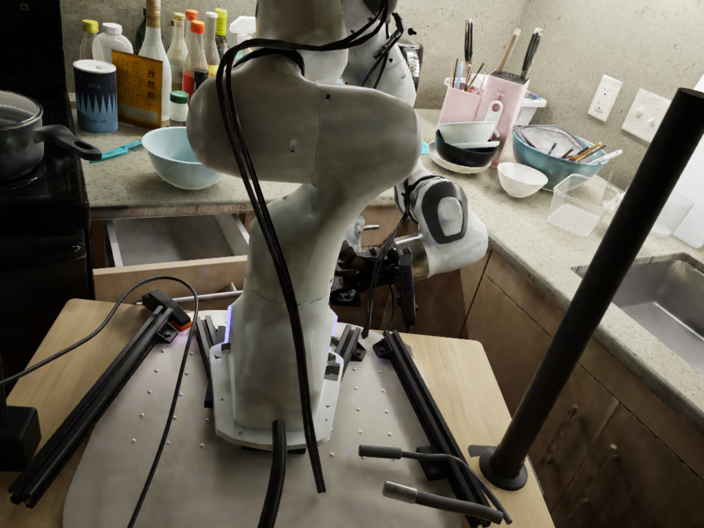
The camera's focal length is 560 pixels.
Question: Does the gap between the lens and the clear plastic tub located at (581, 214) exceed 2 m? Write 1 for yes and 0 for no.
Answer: 0

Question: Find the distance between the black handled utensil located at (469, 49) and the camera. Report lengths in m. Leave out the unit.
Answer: 1.57

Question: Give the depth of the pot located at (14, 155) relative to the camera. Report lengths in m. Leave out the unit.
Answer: 0.89

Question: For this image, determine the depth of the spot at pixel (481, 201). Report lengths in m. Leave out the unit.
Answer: 1.35

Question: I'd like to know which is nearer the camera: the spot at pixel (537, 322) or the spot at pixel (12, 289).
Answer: spot at pixel (12, 289)

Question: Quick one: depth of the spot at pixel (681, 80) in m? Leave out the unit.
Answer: 1.43

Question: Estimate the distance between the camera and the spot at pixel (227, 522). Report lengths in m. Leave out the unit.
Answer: 0.60

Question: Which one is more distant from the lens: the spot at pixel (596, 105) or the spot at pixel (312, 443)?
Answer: spot at pixel (596, 105)

